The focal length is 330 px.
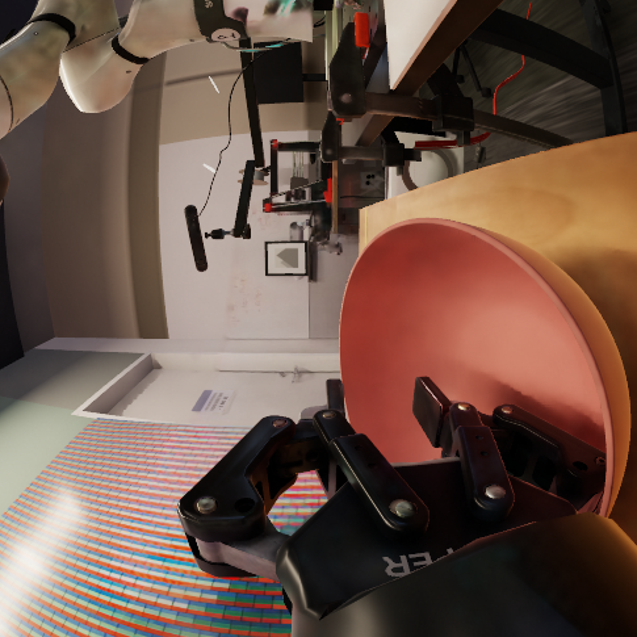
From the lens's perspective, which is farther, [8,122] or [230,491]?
[8,122]

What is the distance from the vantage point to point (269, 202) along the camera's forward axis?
190.0cm

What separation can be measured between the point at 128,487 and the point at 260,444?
3.844ft

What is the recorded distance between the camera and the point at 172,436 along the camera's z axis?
4.035 feet

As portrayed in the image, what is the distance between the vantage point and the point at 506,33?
1.359 feet

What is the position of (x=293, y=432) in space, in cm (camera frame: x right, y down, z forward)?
(-0.9, 4.1, 11.2)

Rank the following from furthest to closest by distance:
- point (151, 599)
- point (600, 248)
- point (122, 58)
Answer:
point (151, 599) > point (122, 58) > point (600, 248)

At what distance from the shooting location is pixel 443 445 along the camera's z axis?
0.412ft

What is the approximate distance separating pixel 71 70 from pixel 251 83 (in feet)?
1.496

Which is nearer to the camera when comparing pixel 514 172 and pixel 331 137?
pixel 514 172

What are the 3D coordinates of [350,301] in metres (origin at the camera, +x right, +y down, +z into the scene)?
(0.018, -0.010, 0.182)

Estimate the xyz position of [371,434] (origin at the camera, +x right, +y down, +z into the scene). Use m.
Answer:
(0.035, 0.076, 0.204)

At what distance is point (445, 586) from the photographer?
30mm

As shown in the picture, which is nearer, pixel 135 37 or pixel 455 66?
pixel 135 37

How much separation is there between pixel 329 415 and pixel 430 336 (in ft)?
0.344

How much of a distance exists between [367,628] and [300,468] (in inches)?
3.41

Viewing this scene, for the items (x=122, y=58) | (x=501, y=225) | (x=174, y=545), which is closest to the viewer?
(x=501, y=225)

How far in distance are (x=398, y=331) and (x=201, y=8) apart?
0.416 m

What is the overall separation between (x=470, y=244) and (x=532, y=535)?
120mm

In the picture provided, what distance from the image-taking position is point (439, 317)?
7.33 inches

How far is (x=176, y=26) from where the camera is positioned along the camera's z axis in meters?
0.261

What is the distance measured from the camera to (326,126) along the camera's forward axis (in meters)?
0.416

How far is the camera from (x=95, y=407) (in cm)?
153.7
